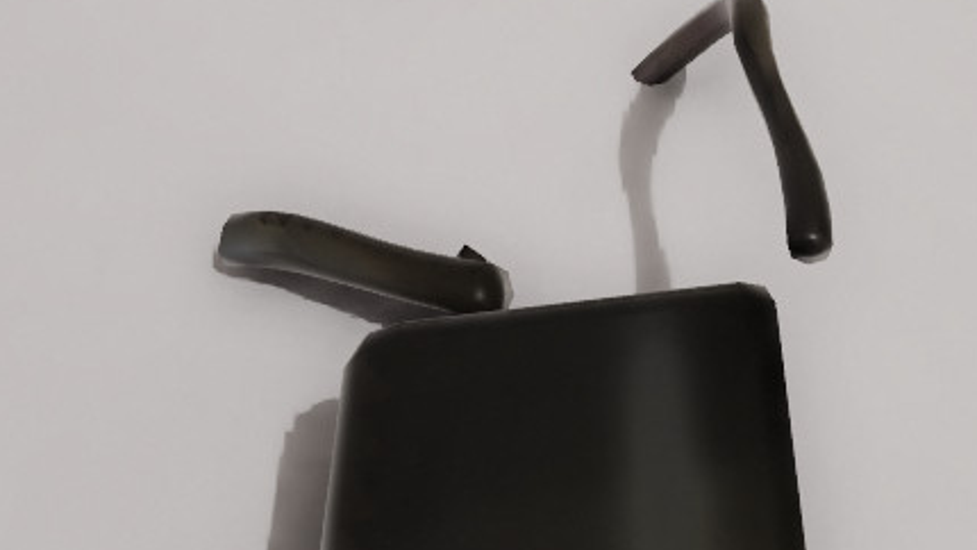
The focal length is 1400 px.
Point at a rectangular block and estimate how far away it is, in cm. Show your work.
Position in the image: (541, 469)
Endpoints: (320, 542), (796, 485)
Apparent size = √((796 − 320)² + (542 − 485)²) = 479 px
True size ≈ 4.1 cm
Distance from the camera = focal length × true size / apparent size = 1400 × 4.1 / 479 = 12.0 cm
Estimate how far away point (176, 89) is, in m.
0.195
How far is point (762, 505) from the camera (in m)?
0.118
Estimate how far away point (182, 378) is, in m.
0.163
